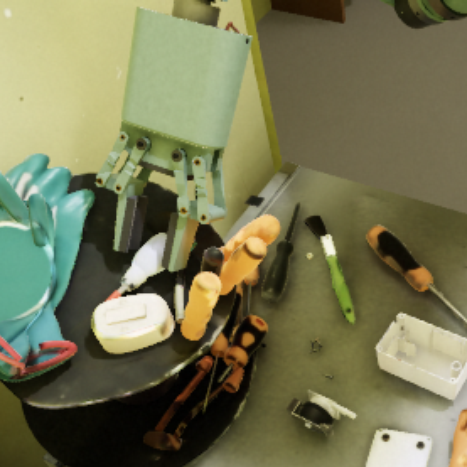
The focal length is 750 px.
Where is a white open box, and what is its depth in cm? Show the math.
Location: (398, 348)
Edges: (413, 382), (437, 327)
Size in pixels = sqrt((437 - 413)^2 + (382 - 327)^2) = 60 px
Physical size ≈ 6.3 cm
Distance = focal length * physical size / size in pixels = 750 * 6.3 / 60 = 78.8 cm
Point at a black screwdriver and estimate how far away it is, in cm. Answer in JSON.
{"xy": [277, 272], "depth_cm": 89.0}
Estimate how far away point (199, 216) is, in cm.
62.4
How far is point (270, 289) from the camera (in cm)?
87.5
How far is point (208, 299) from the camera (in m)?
0.595
